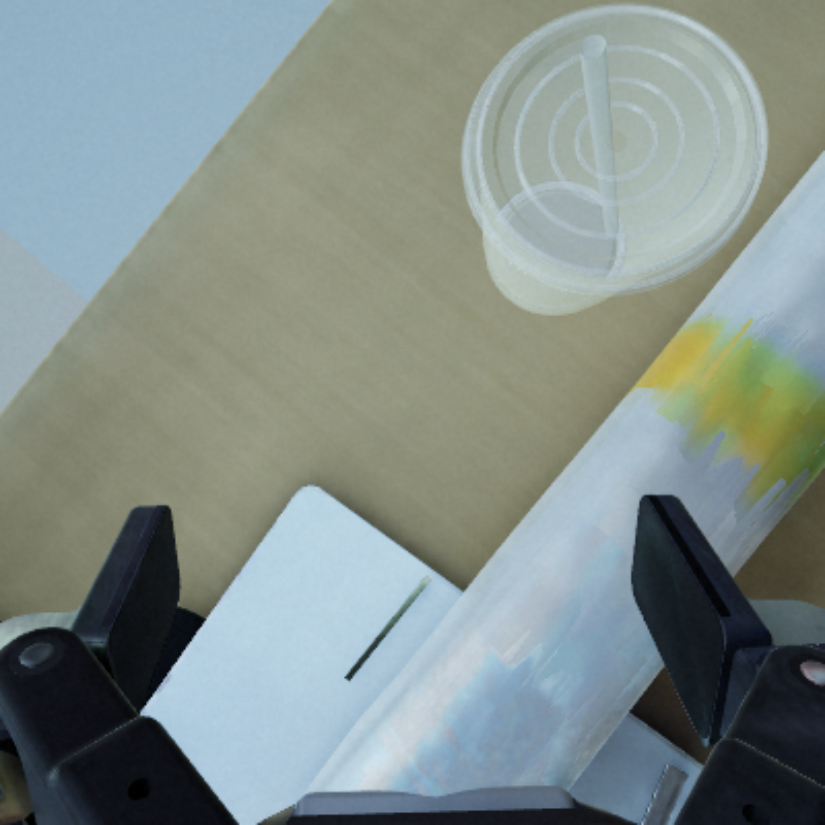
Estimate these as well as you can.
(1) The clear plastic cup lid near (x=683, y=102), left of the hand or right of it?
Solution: Right!
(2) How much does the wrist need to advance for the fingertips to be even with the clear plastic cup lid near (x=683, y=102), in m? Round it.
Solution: Still 0.14 m.
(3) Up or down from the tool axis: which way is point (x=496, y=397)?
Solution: The gripper should go down.
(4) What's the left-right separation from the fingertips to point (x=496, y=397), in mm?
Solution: Around 54 mm to the right.
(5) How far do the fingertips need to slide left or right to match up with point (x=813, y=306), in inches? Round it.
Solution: Estimate: 6 in to the right.
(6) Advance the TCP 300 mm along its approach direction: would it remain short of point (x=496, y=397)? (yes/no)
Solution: No.
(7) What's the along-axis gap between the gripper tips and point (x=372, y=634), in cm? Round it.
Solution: That'd be 14 cm.
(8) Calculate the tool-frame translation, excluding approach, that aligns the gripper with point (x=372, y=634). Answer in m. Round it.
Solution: You'd move 0.01 m to the left and 0.16 m down.
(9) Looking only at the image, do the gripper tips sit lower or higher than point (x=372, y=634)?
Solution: In the image, the gripper tips appear higher than point (x=372, y=634).
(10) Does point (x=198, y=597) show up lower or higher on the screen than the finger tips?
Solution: In the image, point (x=198, y=597) appears lower than the finger tips.
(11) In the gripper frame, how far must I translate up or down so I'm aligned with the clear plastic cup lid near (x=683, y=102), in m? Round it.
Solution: The gripper should go 0.06 m up.
